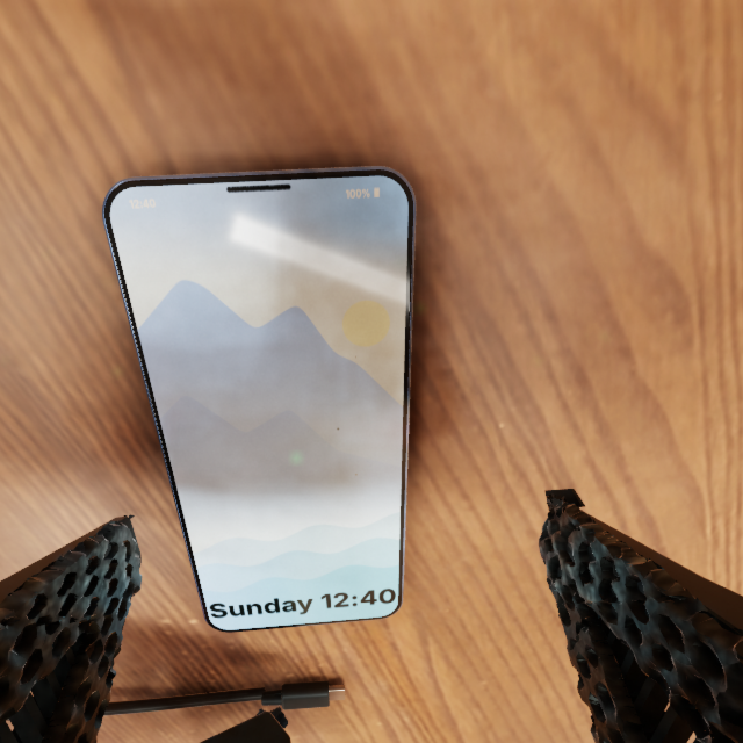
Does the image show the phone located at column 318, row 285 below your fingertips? No.
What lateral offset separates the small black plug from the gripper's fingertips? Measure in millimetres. Left: 12 mm.
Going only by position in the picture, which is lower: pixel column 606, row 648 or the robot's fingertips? Pixel column 606, row 648.
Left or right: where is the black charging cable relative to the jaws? Left.
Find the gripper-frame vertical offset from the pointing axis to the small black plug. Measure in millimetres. Down: 123 mm.
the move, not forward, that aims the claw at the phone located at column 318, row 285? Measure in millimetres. Left: 5 mm and up: 54 mm.
